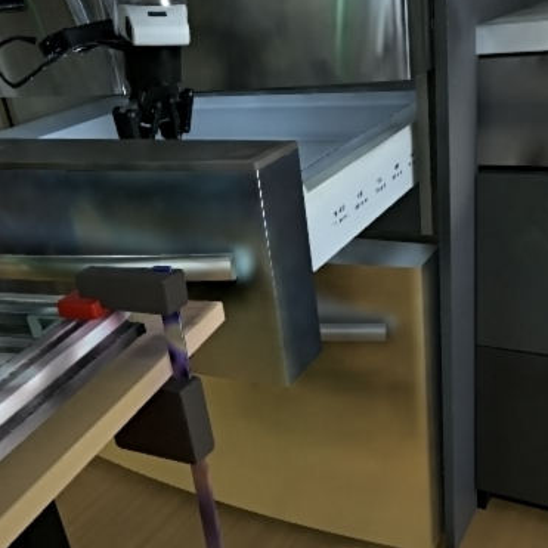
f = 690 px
**Question:** closer to camera: pixel [445, 244] or pixel [390, 49]? Reply in plain English.
**Answer:** Pixel [390, 49] is in front.

**Question:** closer to camera: pixel [129, 440] or pixel [112, 204]? Reply in plain English.
**Answer:** Pixel [129, 440] is in front.

**Question:** closer to camera: pixel [337, 445] or pixel [377, 262]? Reply in plain English.
**Answer:** Pixel [377, 262] is in front.

**Question:** Estimate the true distance between pixel [445, 244] and pixel [390, 49]. Reply in plain English.
**Answer:** Approximately 11.7 inches.

